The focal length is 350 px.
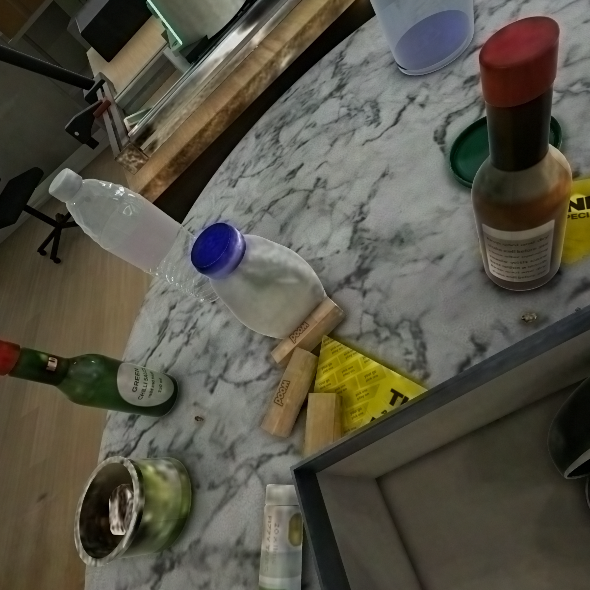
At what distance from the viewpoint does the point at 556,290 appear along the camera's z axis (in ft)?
0.810

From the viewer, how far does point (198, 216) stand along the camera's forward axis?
53.2cm

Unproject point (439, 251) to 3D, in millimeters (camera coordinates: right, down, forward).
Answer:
(127, -38, 305)

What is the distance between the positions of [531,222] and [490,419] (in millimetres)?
124

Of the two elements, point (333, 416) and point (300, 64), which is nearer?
point (333, 416)

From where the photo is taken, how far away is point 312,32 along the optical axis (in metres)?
0.516

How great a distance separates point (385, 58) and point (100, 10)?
3.161ft

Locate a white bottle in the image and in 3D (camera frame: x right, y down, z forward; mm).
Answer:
(281, 281), at (-11, -11, 276)

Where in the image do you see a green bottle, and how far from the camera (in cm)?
[79, 372], 31.7 cm

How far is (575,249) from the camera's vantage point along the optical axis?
9.87 inches

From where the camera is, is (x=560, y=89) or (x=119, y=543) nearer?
(x=119, y=543)

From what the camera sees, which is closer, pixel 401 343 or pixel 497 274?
pixel 497 274

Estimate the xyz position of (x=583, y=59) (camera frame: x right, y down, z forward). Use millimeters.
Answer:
(259, -211, 310)

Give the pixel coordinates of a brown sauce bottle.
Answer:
[513,210]

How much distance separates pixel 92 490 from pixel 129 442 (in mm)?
82

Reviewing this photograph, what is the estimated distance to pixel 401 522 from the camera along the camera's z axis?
0.232 m

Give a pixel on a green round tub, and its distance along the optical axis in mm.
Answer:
(143, 488), 295 mm

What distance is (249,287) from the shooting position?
0.856 ft

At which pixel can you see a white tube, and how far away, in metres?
(274, 555), 0.243 metres

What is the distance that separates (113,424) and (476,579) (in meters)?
0.403

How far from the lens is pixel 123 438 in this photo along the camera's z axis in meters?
0.414

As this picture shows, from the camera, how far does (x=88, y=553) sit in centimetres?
29.1
